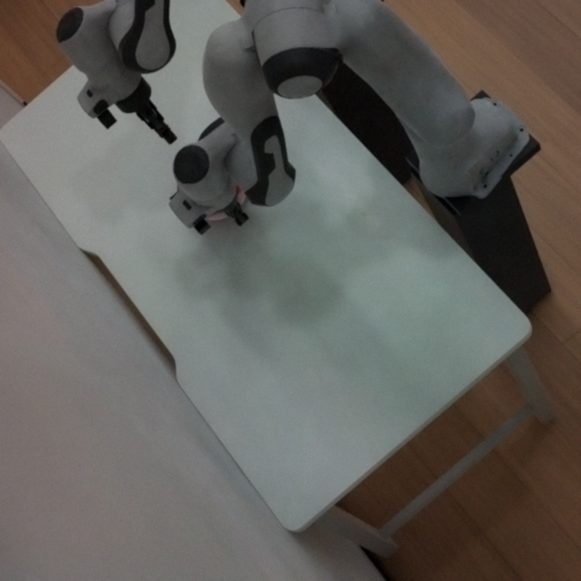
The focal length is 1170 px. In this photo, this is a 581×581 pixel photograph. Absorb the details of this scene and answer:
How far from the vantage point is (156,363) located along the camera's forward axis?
7.578 ft

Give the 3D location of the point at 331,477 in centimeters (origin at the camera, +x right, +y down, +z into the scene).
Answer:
(7.7, 35.1, 220.1)

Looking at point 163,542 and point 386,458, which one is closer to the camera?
point 163,542

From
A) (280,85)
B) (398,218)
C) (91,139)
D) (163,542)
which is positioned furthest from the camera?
(91,139)

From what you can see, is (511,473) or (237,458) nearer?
(237,458)

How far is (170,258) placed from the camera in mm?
2469

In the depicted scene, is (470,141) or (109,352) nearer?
(109,352)

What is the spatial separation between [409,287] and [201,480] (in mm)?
624

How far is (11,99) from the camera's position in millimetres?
3474

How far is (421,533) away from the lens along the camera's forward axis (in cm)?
285.8

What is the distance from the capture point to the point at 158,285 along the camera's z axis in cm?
245.6

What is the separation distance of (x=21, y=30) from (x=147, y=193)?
59.43 inches

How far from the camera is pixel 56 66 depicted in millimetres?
3698

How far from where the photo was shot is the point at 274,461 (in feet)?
7.373

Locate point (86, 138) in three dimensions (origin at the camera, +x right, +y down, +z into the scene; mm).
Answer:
(-459, -343, 2641)

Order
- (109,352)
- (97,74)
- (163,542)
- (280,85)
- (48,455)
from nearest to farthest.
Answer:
(48,455), (163,542), (280,85), (109,352), (97,74)

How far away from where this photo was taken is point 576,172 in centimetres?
303.3

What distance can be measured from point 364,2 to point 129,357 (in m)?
0.775

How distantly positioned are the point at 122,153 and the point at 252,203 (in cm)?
60.0

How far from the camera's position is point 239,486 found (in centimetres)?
211.4

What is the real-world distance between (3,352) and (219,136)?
738mm

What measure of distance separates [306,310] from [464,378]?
0.351 m

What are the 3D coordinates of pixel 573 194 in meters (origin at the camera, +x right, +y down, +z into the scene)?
(0.726, -0.246, 3.016)
